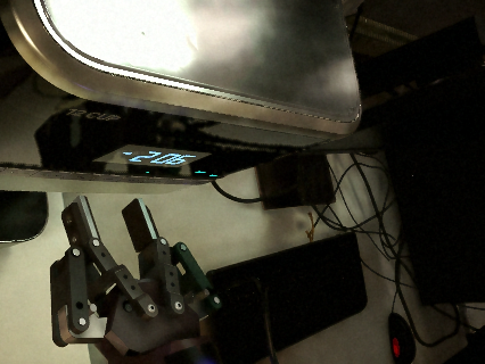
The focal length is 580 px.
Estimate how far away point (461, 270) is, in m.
1.34
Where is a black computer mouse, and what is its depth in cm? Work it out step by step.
Position in the image: (402, 345)
Edge pixels: (389, 340), (413, 336)
Apparent size = √((413 − 389)² + (340 − 336)²) = 24 px
Real size ≈ 5.0 cm
Distance from the camera = focal length × real size ÷ apparent size = 580 × 5.0 ÷ 24 = 120.8 cm
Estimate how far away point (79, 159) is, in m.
0.25
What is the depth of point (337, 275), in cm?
111.4
